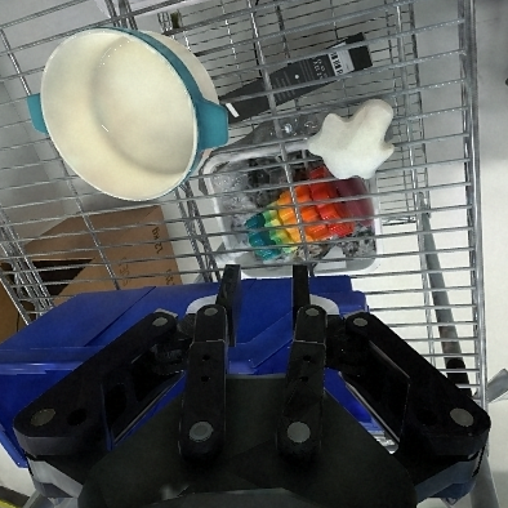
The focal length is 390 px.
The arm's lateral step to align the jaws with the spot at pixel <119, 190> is 12.6 centimetres to the left.
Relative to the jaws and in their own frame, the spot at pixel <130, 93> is 12.3 centimetres to the left, 7.6 centimetres up and 17.9 centimetres forward.
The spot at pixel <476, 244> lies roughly 21.4 centimetres from the fingertips.
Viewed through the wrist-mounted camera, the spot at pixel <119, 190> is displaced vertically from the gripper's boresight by 0.4 centimetres up.
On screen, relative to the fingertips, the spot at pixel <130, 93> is higher.
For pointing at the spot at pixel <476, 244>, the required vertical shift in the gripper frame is down.
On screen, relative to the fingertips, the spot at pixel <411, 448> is lower.
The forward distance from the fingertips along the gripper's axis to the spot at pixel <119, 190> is 13.3 centimetres.
